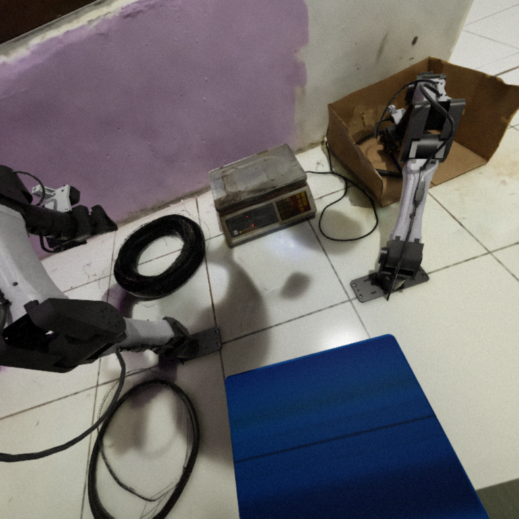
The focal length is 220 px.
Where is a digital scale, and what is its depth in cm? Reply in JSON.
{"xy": [274, 205], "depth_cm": 77.8}
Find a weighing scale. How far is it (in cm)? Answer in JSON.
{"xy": [285, 167], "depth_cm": 79.1}
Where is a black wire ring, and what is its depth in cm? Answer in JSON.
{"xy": [164, 510], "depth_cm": 48.8}
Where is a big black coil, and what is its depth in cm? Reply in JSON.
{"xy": [182, 272], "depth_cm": 76.2}
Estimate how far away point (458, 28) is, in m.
0.787
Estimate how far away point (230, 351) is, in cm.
64.6
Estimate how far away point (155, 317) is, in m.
0.756
